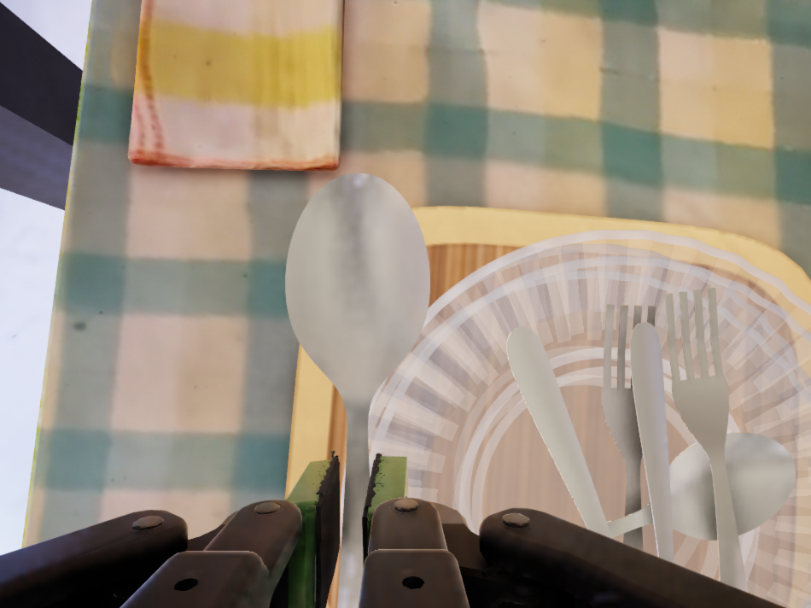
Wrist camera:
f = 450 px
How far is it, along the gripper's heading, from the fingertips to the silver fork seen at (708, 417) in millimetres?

51 mm.

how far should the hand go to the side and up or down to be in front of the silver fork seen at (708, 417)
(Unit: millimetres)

It needs 130 mm right and 10 mm up.

